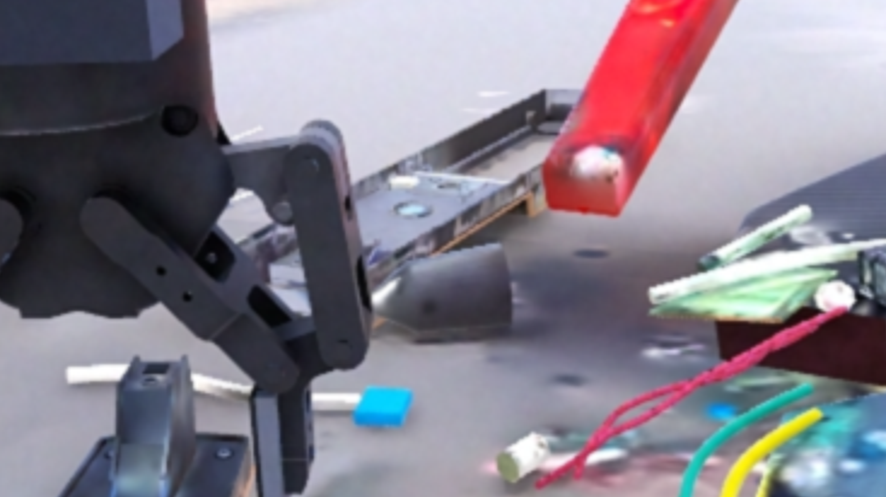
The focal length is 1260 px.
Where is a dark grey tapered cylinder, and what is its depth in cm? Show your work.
Location: (469, 300)
Endpoints: (437, 256), (446, 330)
Apparent size = sqrt((446 - 437)^2 + (330 - 256)^2) = 75 px
Real size: about 3.0 cm
Depth = focal length * real size / apparent size = 1260 * 3.0 / 75 = 50.4 cm
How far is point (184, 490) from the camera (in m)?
0.382
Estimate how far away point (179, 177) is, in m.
0.306
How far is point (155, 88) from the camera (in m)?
0.286
